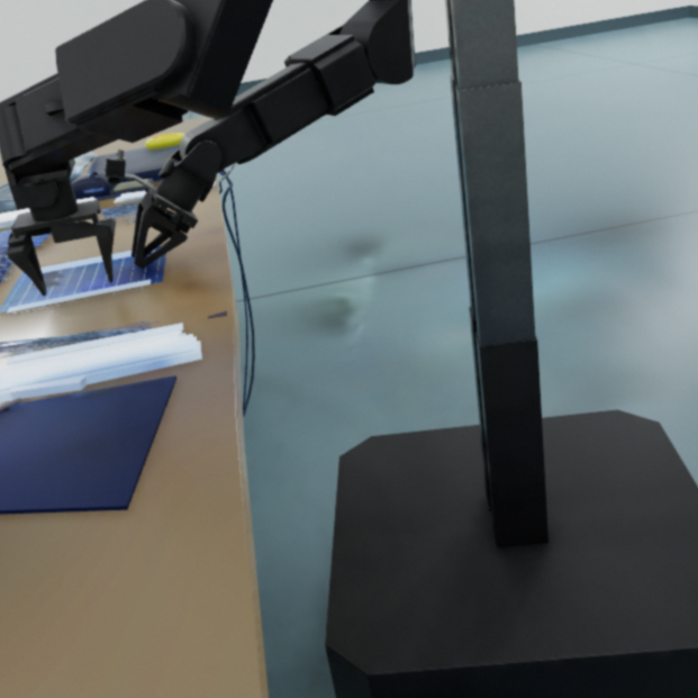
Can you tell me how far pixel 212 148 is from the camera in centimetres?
112.0

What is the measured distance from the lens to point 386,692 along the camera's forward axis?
1.119 meters

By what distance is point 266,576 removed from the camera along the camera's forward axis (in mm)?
1685

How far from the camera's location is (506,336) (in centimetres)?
114.2

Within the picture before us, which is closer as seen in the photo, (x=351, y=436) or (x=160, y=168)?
(x=160, y=168)

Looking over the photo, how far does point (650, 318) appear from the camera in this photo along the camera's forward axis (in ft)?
8.163

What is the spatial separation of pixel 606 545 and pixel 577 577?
0.085 m

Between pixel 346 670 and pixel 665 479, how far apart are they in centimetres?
62.8

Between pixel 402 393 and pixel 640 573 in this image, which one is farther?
pixel 402 393

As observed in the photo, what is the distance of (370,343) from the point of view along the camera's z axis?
261.9 centimetres

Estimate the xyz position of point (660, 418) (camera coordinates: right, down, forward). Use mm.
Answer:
(749, 168, 1994)

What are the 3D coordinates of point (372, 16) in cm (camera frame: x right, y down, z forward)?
(3.4, -47.9, 119.4)

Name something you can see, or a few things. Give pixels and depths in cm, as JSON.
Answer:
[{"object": "white strips", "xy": [135, 335], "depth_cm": 92.5}]

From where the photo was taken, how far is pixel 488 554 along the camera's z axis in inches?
50.56

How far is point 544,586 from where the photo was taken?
1.205m

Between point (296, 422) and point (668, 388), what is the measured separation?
96.9 centimetres

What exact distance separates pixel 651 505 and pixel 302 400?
1.185 meters

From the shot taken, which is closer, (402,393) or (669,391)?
(669,391)
